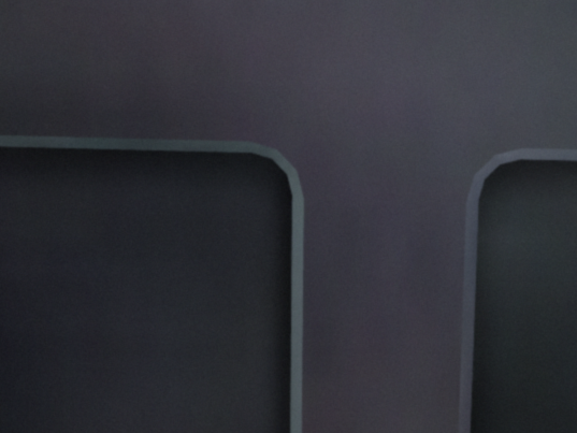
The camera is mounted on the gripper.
the point at (566, 362) z-depth (centimeters): 11.7
the point at (334, 337) distance from lens (centimeters): 10.5
distance between the point at (544, 379) and the point at (16, 184) (centimeters): 4.8
the point at (544, 379) z distance from camera (centimeters): 11.8
